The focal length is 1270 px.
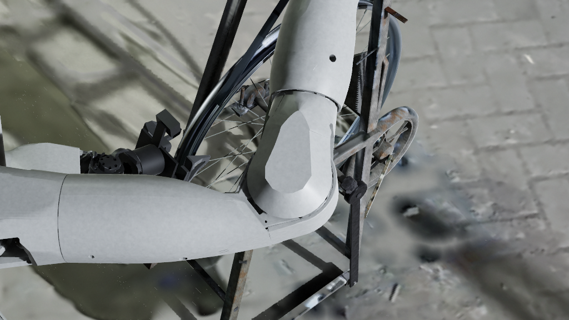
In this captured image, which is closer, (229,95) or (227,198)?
(227,198)

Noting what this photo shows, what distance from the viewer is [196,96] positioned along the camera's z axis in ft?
8.290

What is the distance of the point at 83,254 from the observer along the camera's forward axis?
158.3 centimetres

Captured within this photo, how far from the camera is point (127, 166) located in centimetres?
229.1

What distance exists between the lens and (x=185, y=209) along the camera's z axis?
1.561m

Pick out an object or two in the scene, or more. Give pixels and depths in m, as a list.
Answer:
- pedal-powered wheeled machine [351,149]: 2.632 m

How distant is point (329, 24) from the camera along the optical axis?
163.6 centimetres

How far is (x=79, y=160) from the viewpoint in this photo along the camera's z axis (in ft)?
7.274

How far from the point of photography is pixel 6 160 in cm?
217.9

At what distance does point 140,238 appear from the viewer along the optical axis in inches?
61.50

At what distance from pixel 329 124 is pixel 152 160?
73.5 centimetres

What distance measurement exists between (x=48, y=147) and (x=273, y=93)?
0.705 meters

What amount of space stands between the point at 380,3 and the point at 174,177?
512 millimetres

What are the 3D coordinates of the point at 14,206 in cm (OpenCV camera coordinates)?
(-33.5, 5.8, 157.1)

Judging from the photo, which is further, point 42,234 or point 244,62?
point 244,62

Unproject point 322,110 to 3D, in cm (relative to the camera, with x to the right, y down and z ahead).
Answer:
(4.8, -6.3, 160.6)

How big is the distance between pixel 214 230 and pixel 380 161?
1508 mm

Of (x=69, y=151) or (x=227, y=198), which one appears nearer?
(x=227, y=198)
